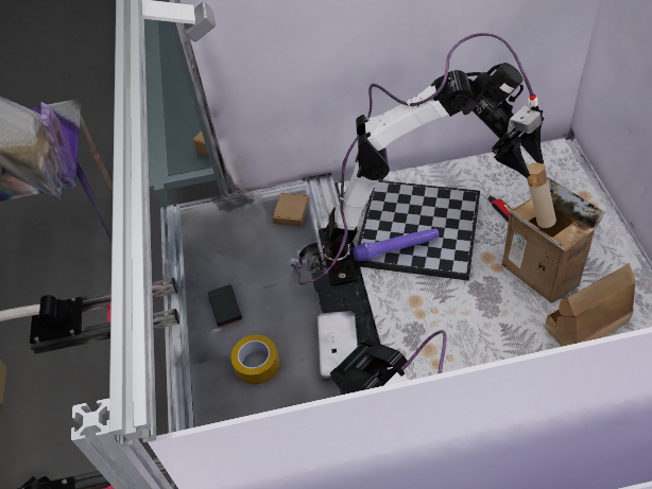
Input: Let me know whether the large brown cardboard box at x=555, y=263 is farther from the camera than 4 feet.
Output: Yes
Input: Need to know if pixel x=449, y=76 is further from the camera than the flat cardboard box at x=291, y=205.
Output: No
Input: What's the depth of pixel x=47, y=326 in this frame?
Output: Roughly 5.9 feet
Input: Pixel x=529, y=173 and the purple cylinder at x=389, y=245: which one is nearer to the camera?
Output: Pixel x=529, y=173
